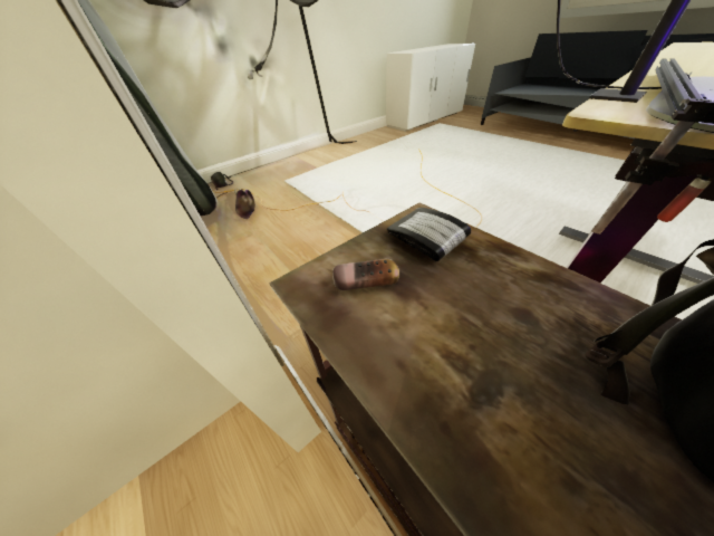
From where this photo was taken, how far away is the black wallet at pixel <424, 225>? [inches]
~16.5 inches.
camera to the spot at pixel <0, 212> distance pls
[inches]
~14.8 inches.
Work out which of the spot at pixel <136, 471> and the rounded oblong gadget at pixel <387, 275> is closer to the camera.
The rounded oblong gadget at pixel <387, 275>.
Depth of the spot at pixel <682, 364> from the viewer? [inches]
~8.9 inches.
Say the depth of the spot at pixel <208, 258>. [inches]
~12.3 inches.
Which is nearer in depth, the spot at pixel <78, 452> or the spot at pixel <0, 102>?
The spot at pixel <0, 102>.
